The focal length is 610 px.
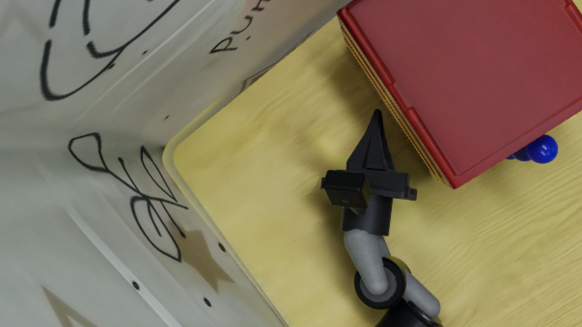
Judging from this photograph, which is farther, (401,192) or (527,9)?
(401,192)

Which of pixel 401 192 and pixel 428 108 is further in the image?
pixel 401 192

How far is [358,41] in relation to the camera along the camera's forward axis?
60.4 centimetres

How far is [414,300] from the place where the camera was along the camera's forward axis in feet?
2.212

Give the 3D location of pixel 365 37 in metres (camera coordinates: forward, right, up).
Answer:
(0.605, 0.074, 0.125)

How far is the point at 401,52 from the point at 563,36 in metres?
0.152

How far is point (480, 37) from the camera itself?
590mm

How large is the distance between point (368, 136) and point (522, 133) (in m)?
0.180

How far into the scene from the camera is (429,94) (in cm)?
59.9

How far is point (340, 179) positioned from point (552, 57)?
9.25 inches

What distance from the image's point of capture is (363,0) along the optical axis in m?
0.604

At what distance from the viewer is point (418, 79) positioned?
59.9cm

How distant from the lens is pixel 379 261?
676 millimetres

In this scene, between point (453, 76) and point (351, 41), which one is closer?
point (453, 76)

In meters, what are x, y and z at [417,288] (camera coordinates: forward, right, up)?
(0.678, 0.140, -0.139)

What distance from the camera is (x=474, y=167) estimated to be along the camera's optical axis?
593 mm

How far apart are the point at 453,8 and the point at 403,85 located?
87mm

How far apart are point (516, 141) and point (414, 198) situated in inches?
6.30

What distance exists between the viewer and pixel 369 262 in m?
0.673

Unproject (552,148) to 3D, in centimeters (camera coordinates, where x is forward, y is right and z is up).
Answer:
(59.9, 25.6, 1.5)

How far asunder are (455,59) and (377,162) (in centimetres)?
15.0
